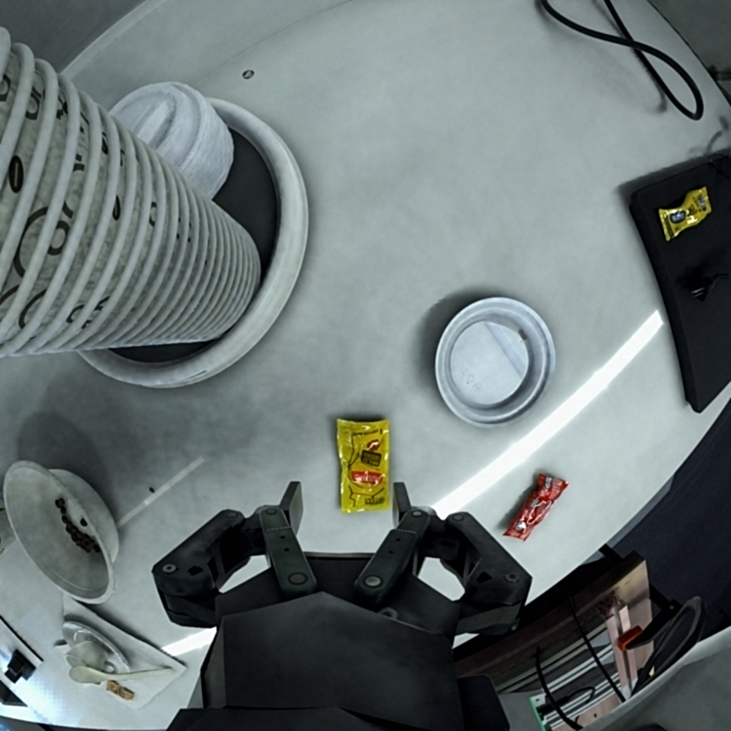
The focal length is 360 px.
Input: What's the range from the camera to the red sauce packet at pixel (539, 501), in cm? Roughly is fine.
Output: approx. 26 centimeters
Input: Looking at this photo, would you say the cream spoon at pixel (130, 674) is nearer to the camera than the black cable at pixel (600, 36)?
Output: no
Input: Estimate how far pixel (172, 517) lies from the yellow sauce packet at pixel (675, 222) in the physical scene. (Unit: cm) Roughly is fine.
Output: approx. 53 centimeters
